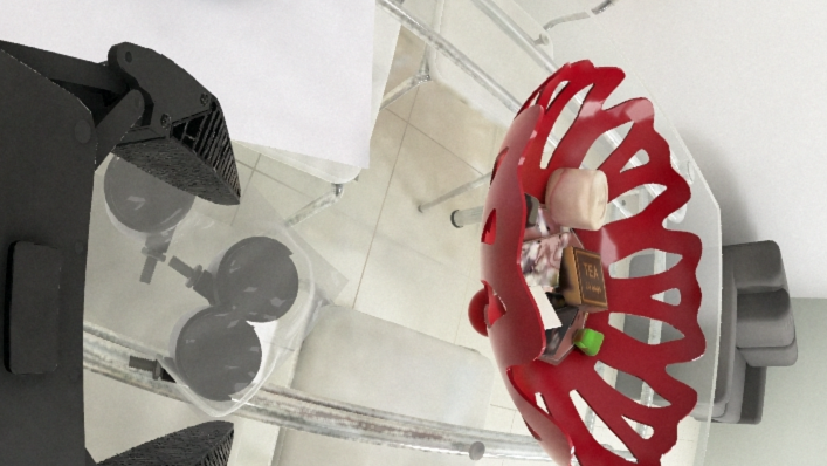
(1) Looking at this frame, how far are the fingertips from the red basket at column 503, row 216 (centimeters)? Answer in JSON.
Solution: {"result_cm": 13.0}
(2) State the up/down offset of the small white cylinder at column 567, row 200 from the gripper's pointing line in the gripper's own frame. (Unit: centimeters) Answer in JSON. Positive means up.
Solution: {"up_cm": 9.0}
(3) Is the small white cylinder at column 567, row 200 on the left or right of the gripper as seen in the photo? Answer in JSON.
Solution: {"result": "right"}
